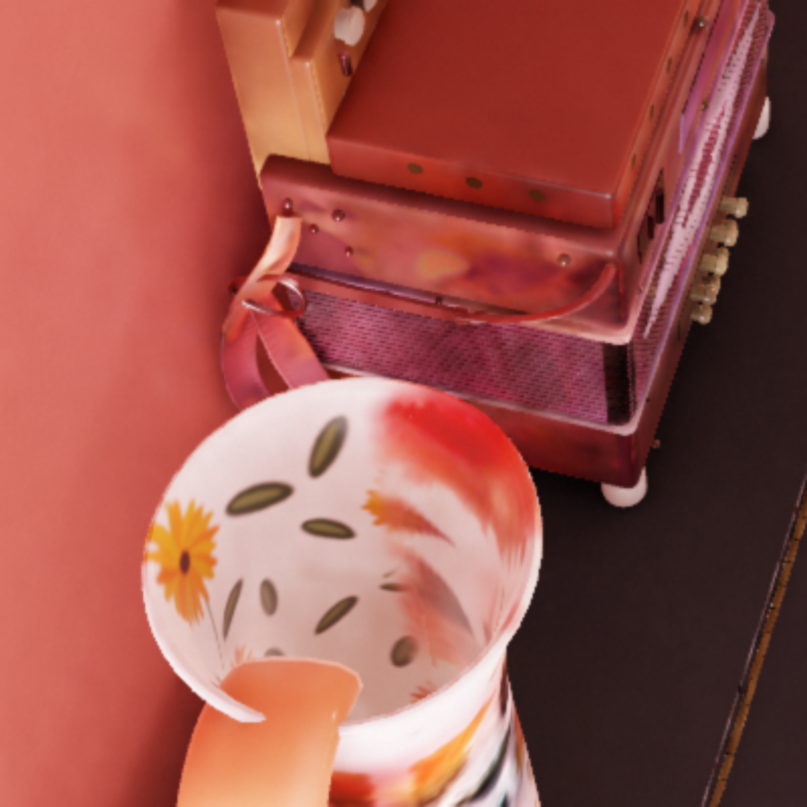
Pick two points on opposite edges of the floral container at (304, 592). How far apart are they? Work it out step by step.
Real size ≈ 12.0 cm
Endpoints: (143, 592), (532, 592)
Size in the image = 532 - 143 = 389 px
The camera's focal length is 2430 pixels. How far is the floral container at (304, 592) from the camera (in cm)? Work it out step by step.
Depth = focal length * real size / size in the image = 2430 * 12.0 / 389 = 75.0 cm
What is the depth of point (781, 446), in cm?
115.4
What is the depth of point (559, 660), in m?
1.098
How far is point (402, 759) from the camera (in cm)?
76.3
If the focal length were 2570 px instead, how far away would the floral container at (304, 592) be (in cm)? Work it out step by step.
Depth = focal length * real size / size in the image = 2570 * 12.0 / 389 = 79.3 cm
